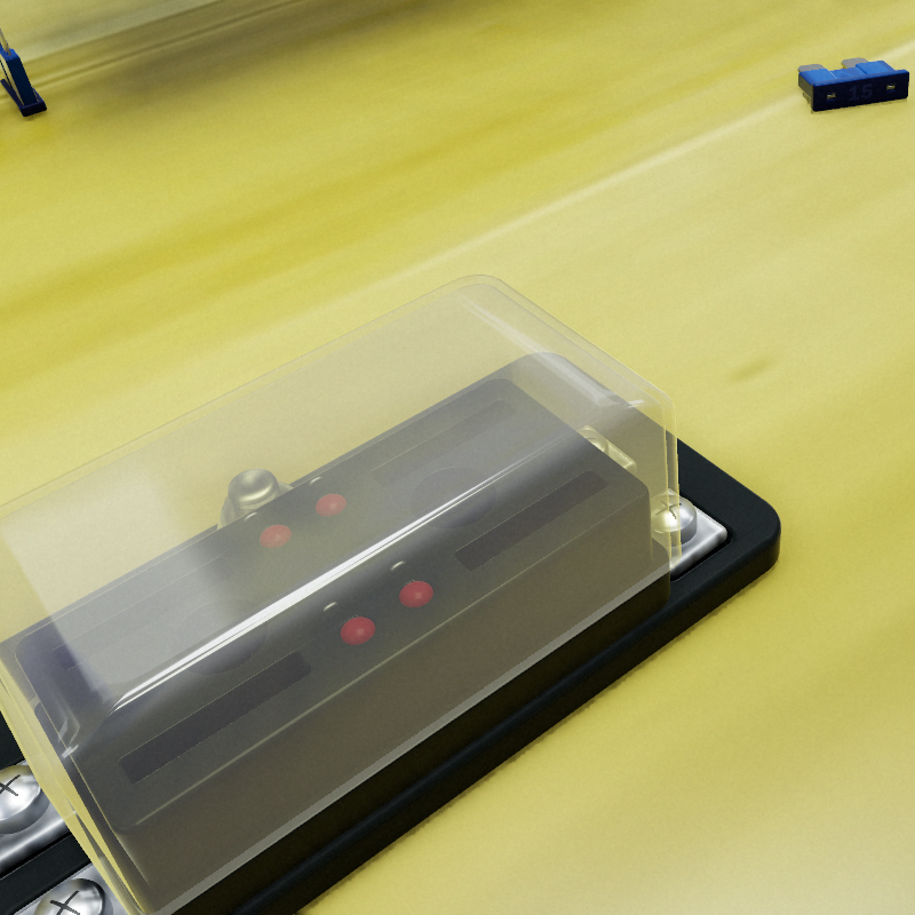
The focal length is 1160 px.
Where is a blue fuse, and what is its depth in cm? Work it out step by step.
Position in the image: (846, 84)
Endpoints: (801, 89), (909, 74)
Apparent size = √((909 − 801)² + (89 − 74)²) = 109 px
Real size ≈ 2.1 cm
Distance from the camera = focal length × real size ÷ apparent size = 1160 × 2.1 ÷ 109 = 22.3 cm
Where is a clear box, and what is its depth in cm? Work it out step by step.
Position in the image: (384, 556)
Endpoints: (21, 751), (603, 350)
Apparent size = √((603 − 21)² + (751 − 350)²) = 707 px
Real size ≈ 6.3 cm
Distance from the camera = focal length × real size ÷ apparent size = 1160 × 6.3 ÷ 707 = 10.3 cm
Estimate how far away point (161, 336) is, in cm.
19.0
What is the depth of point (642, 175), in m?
0.216
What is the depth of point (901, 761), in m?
0.123
